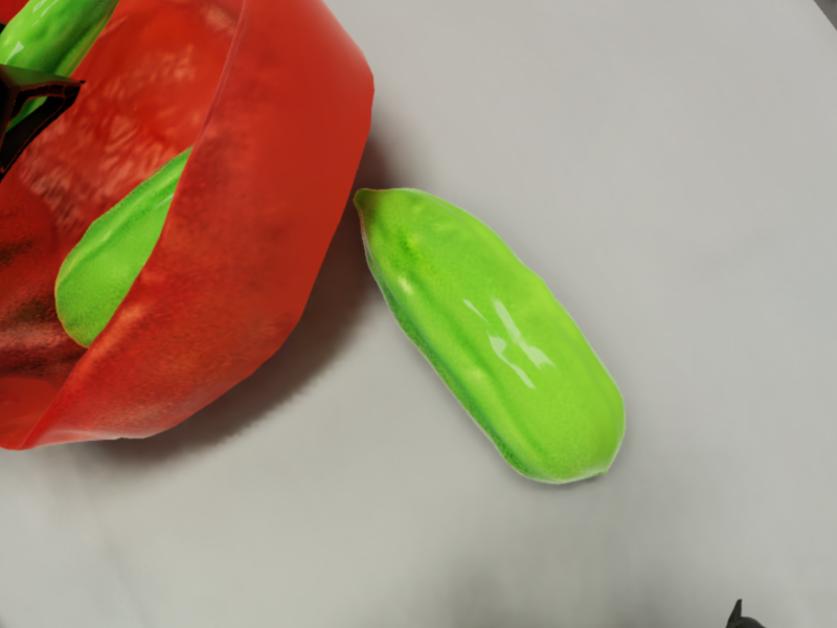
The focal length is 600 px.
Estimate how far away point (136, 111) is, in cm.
23.8
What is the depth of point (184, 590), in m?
0.219
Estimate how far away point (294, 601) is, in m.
0.216
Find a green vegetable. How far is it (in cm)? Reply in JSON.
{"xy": [511, 367], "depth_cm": 17.3}
